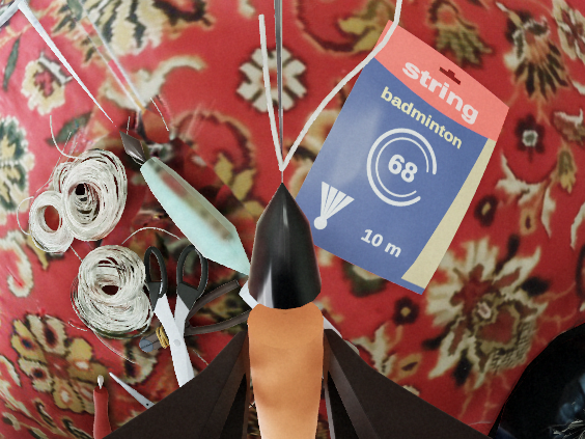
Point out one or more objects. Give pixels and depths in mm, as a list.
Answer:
- black handled scissors [176,331]: 229 mm
- white string coils [76,177]: 195 mm
- dark brown handled pliers [213,295]: 232 mm
- blue string packet [381,224]: 238 mm
- black plastic bag [574,400]: 232 mm

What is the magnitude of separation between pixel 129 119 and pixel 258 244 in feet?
0.607

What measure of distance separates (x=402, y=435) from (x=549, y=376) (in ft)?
1.212

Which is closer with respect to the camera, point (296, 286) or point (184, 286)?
point (296, 286)

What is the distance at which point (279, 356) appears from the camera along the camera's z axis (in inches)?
3.24

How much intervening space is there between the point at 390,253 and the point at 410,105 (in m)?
0.112

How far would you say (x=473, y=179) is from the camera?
240 millimetres

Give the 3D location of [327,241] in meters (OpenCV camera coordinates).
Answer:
(0.025, 0.016, 0.238)

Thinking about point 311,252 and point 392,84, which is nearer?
point 311,252

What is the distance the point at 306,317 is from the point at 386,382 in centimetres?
3.0

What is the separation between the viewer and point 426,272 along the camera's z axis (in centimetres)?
25.0

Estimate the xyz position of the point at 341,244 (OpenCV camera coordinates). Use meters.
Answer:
(0.036, 0.018, 0.239)

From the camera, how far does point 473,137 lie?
233 millimetres

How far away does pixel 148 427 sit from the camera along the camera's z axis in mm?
48

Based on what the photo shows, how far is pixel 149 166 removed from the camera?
7.82 inches

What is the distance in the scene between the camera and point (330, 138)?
22.5cm

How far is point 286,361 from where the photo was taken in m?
0.083

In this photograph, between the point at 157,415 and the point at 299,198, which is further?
the point at 299,198
